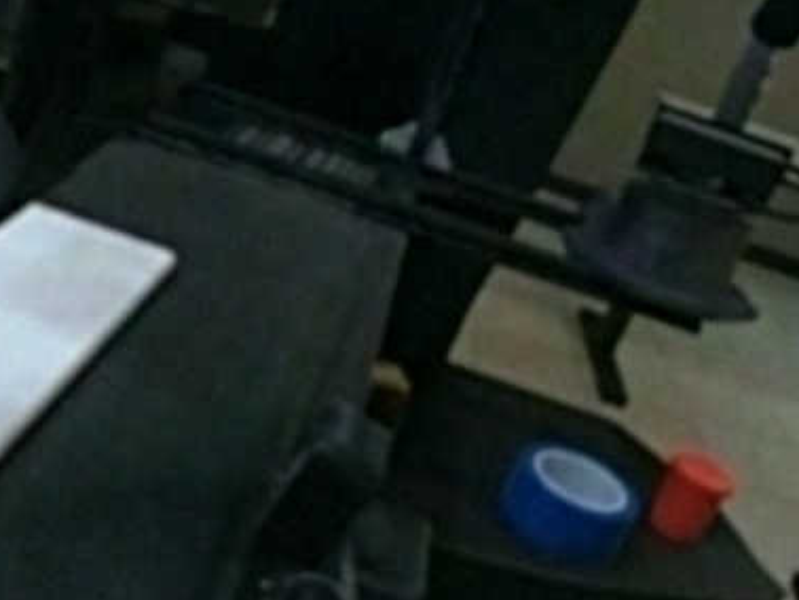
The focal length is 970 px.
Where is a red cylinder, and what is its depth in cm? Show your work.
Location: (685, 512)
Endpoints: (672, 536), (710, 460)
Apparent span = √((710 - 672)² + (536 - 460)²) = 85 px
Physical span ≈ 7.6 cm
Depth = focal length · physical span / apparent span = 970 · 7.6 / 85 = 86.7 cm
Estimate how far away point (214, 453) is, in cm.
39.7
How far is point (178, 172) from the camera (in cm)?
71.4
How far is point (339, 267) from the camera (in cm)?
63.7
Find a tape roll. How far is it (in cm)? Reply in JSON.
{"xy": [552, 478], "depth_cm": 85.2}
